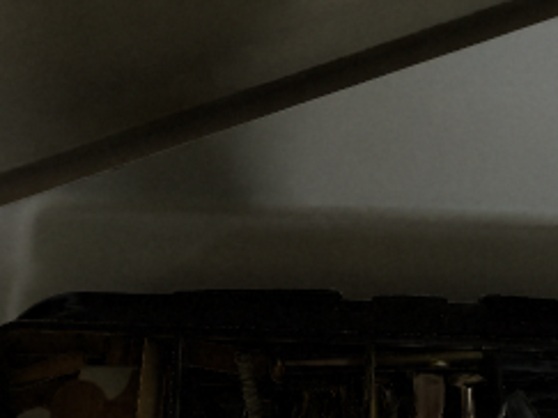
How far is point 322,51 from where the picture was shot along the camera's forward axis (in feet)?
1.357

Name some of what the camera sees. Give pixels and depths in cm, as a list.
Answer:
- dowel [152,384]: 21.2 cm

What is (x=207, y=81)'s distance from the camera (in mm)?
382

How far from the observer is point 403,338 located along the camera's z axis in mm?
211

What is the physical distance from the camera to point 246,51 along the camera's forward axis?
344 millimetres

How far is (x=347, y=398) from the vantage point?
0.714 ft
